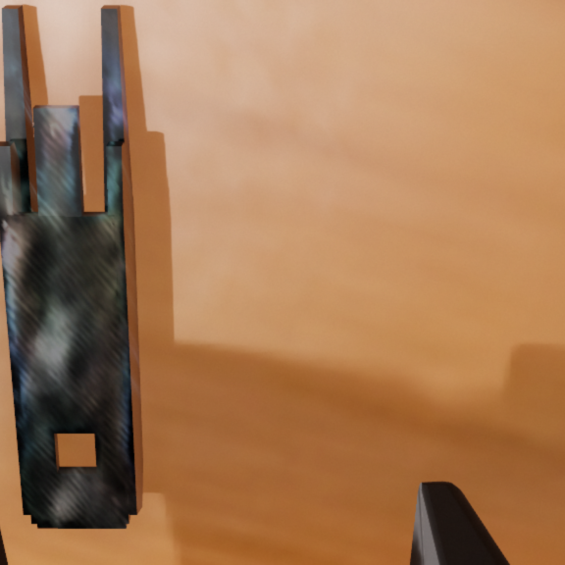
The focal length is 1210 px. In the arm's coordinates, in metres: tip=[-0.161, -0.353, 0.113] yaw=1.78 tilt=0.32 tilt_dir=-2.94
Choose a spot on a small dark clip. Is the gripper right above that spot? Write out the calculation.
Small dark clip: pixel (58, 270)
Going straight down, the gripper lands at: (223, 362)
Gap right in the image ~ -0.016 m
Gap up in the image ~ 0.016 m
Image right, in the arm's axes = (cos(yaw), sin(yaw)) = (cos(1.78), sin(1.78)) = (-0.208, 0.978)
Image up, in the arm's axes = (-sin(yaw), cos(yaw)) = (-0.978, -0.208)
Move = gap right * image right + gap up * image up = -0.016 * (-0.208, 0.978) + 0.016 * (-0.978, -0.208) = (-0.012, -0.019) m
Target = tip + move = (-0.161, -0.353) + (-0.012, -0.019) = (-0.173, -0.372) m
Distance to move = sqrt((-0.012)**2 + (-0.019)**2) = 0.022 m
Lined up (within 0.02 m)? 0.022 >= 0.02, so no
